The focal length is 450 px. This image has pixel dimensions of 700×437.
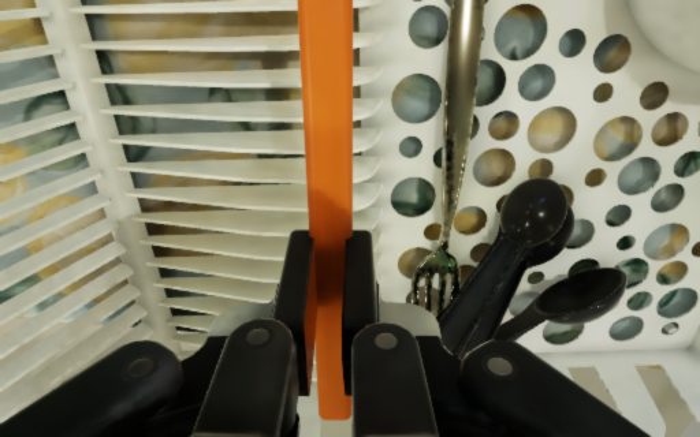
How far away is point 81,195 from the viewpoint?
25.7cm

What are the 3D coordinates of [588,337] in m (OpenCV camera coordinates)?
(0.157, 0.079, 0.300)

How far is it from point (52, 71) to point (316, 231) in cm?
19.3

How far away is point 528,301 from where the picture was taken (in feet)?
0.984

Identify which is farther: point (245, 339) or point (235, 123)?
point (235, 123)

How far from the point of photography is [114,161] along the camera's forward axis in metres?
0.233

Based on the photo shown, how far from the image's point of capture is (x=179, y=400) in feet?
0.246

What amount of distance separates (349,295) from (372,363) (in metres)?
0.021

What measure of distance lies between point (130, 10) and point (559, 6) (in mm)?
186

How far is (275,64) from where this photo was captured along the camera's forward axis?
0.735 feet

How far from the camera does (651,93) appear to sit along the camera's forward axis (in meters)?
0.234

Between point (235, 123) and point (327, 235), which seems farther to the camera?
point (235, 123)

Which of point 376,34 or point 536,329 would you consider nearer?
point 376,34

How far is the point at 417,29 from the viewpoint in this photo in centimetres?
21.7

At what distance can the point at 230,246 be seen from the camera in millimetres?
248

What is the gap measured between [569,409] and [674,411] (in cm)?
185.1

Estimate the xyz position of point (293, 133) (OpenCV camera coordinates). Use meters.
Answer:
(-0.028, -0.043, 0.226)
